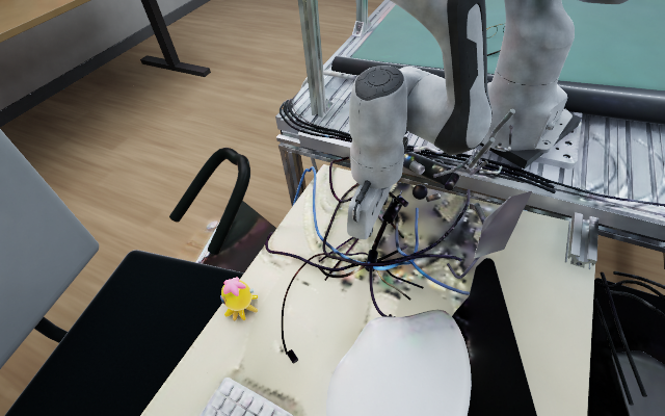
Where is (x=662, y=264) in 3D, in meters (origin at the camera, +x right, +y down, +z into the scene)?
(1.250, 0.215, 1.455)

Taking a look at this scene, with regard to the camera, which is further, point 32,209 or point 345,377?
point 32,209

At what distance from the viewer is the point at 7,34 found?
61.24 inches

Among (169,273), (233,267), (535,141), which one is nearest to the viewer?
(535,141)

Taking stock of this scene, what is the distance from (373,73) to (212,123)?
1.934 m

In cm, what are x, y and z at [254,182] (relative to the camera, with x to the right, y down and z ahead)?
(-39.2, -12.7, 191.8)

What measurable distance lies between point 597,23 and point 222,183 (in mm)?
1624

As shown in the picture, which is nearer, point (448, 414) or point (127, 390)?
point (448, 414)

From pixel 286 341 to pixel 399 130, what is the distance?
0.370 metres

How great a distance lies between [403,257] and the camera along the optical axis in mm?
686

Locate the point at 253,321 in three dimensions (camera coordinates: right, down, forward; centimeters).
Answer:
(-13.1, 18.8, 63.5)

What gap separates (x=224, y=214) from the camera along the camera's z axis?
1042mm

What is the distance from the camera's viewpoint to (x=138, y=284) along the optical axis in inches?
40.24

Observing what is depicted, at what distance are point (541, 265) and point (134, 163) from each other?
2047 millimetres

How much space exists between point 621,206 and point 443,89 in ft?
1.444

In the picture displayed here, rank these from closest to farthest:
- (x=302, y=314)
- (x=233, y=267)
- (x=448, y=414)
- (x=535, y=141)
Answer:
1. (x=448, y=414)
2. (x=302, y=314)
3. (x=535, y=141)
4. (x=233, y=267)

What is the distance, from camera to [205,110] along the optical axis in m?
2.386

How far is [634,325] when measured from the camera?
67.8cm

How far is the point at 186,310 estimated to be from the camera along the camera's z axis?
960 millimetres

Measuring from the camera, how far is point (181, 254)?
5.405 ft

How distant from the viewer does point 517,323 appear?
0.601 metres

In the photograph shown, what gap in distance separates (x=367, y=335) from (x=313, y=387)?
10.8 cm

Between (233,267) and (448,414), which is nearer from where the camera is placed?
(448,414)
